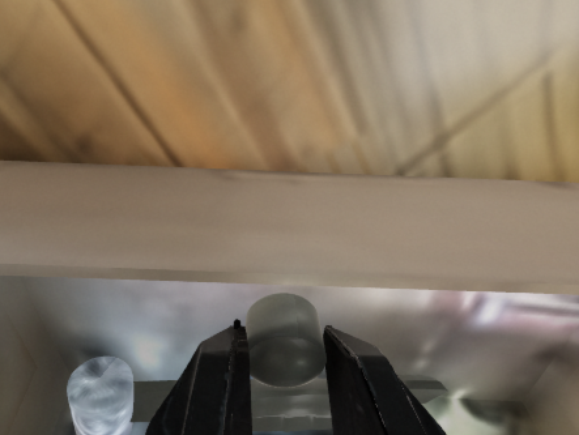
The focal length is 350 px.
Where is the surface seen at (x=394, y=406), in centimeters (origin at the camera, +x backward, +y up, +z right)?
(-6.0, -3.3, 1.8)

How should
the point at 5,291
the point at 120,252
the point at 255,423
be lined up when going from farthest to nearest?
the point at 255,423
the point at 5,291
the point at 120,252

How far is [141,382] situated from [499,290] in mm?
127

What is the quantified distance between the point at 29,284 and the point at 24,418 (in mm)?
44

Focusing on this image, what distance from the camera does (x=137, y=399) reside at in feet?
0.38

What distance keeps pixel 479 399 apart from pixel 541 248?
113 millimetres

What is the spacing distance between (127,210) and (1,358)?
70 mm

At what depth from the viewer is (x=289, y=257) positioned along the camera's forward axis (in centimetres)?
5.5

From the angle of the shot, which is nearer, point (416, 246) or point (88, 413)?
point (416, 246)

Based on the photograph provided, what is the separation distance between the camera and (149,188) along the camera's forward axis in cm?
7.9

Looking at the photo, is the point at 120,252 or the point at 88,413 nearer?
the point at 120,252

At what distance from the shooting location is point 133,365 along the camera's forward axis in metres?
0.12

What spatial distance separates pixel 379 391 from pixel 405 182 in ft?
0.18

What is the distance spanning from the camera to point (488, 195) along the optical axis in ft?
0.31

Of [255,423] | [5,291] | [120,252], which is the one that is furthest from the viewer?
[255,423]

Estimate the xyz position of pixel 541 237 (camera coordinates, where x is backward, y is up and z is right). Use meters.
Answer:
(-0.076, -0.005, 0.050)

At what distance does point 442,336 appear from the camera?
0.13m

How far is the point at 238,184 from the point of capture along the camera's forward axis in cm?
8.6

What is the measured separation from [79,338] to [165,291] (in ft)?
0.14

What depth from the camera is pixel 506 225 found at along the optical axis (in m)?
0.08

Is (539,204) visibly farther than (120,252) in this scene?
Yes

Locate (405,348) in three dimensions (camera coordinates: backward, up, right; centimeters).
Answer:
(-13.1, -4.9, 4.3)

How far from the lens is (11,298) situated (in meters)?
0.10
